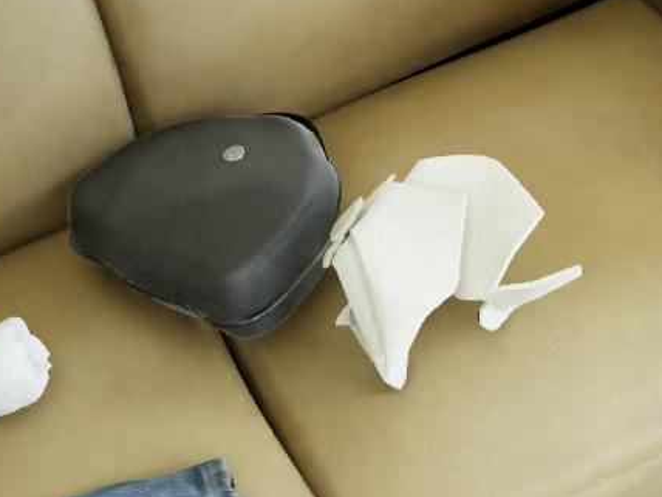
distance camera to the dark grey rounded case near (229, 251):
1.29 m
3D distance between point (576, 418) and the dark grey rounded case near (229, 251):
0.35 m
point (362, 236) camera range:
1.25 m
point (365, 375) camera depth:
1.33 m
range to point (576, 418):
1.30 m
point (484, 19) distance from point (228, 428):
0.55 m
